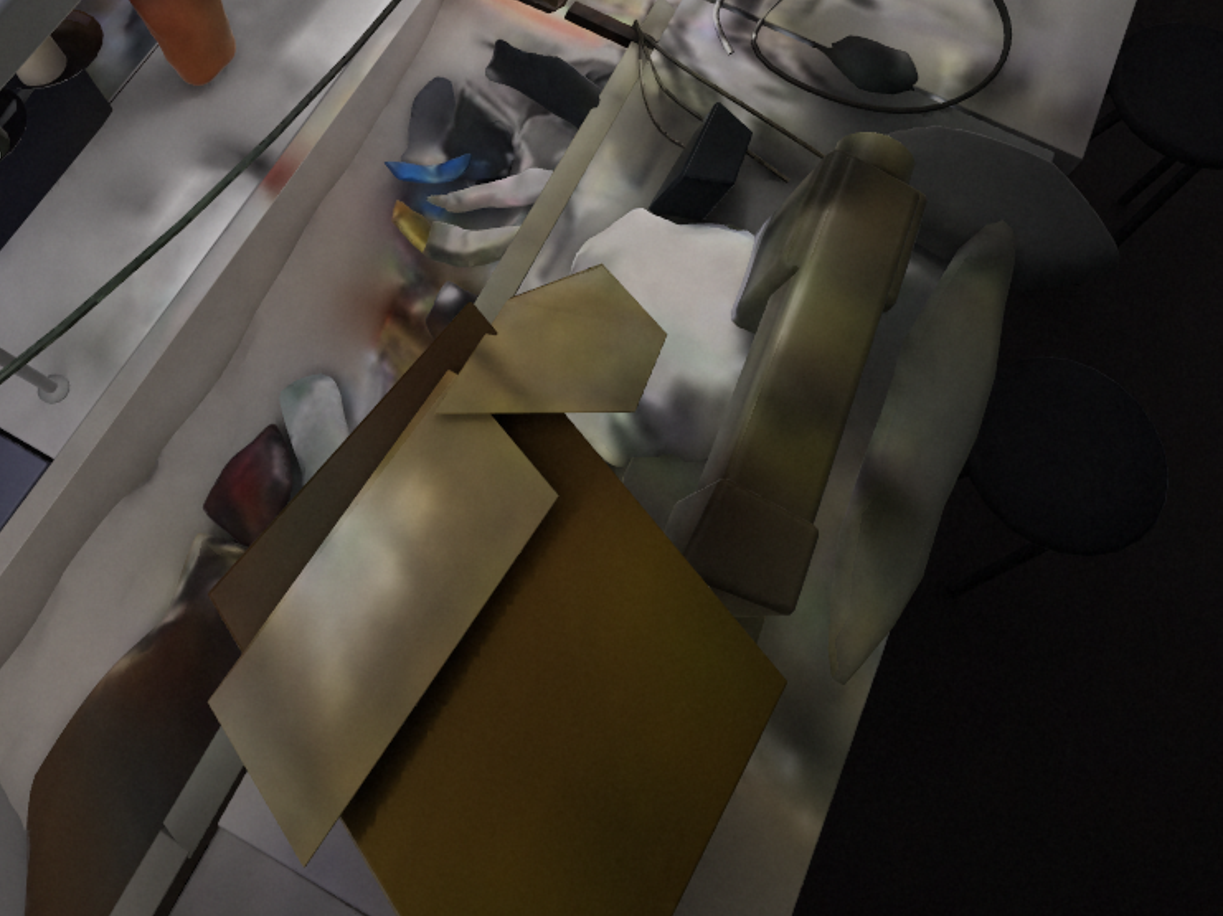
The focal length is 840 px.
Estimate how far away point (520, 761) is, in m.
0.579
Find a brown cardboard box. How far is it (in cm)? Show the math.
Position in the image: (448, 651)
Endpoints: (330, 455), (724, 808)
Size in the image = √((724 − 330)² + (808 − 455)²) = 529 px
Real size ≈ 37.6 cm
Depth = focal length × real size ÷ size in the image = 840 × 37.6 ÷ 529 = 59.7 cm
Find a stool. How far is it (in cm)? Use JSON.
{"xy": [1187, 73], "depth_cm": 151.8}
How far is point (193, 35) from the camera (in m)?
1.038
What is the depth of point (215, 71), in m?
1.107
